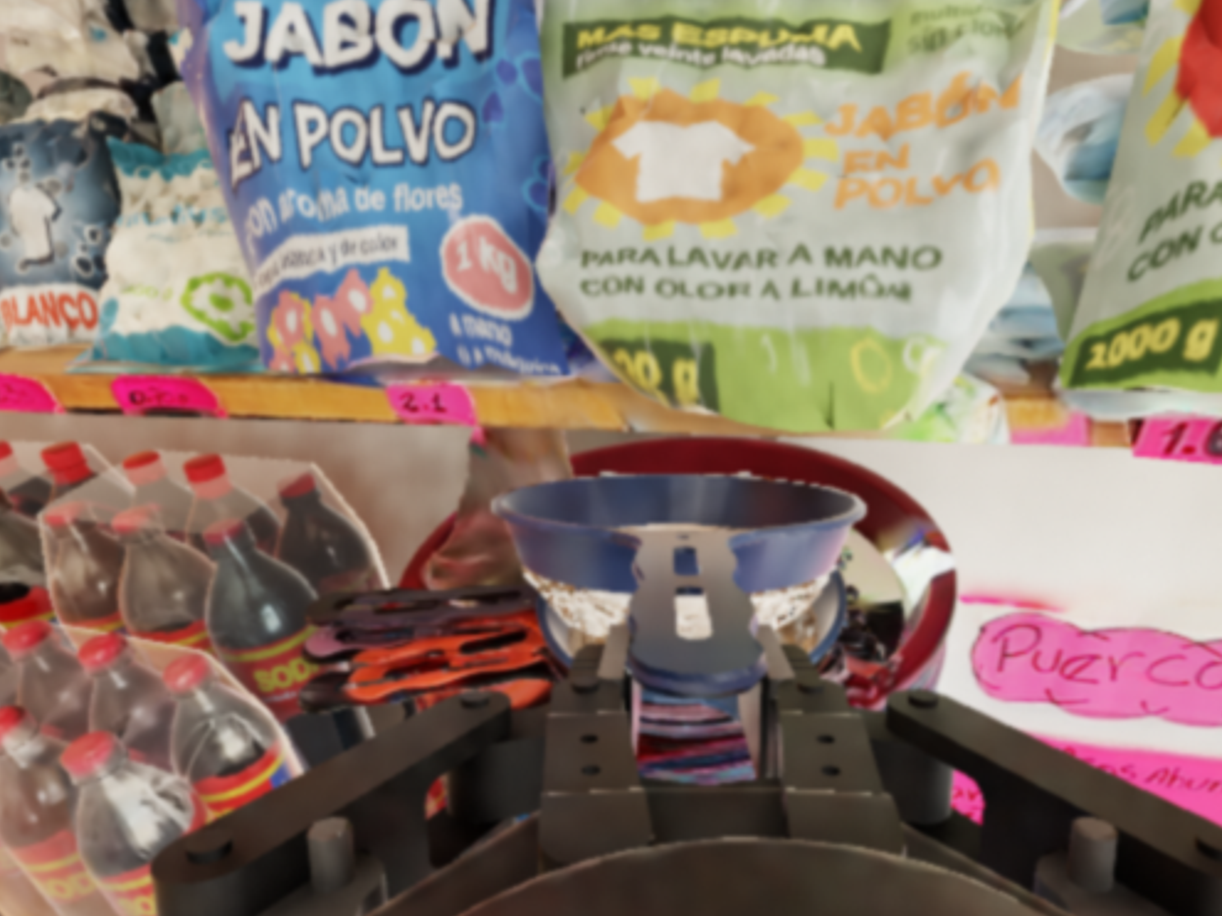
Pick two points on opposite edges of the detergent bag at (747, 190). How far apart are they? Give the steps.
Real size ≈ 15.9 cm
Endpoints: (555, 188), (1031, 193)
Size in the image = sqrt((1031 - 555)^2 + (193 - 188)^2) = 476 px
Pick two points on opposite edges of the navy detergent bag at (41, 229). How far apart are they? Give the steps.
Real size ≈ 13.2 cm
Endpoints: (41, 114), (41, 345)
Size in the image = 345 - 114 = 231 px
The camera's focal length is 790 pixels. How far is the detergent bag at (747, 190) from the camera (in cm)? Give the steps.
Depth = focal length * real size / size in the image = 790 * 15.9 / 476 = 26.4 cm
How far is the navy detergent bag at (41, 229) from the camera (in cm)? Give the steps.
Depth = focal length * real size / size in the image = 790 * 13.2 / 231 = 45.1 cm
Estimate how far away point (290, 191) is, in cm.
32.7
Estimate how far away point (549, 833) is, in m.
0.08
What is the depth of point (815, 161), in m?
0.26
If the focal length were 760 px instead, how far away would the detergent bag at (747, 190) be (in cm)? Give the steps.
Depth = focal length * real size / size in the image = 760 * 15.9 / 476 = 25.4 cm
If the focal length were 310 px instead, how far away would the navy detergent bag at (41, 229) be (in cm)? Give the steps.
Depth = focal length * real size / size in the image = 310 * 13.2 / 231 = 17.7 cm
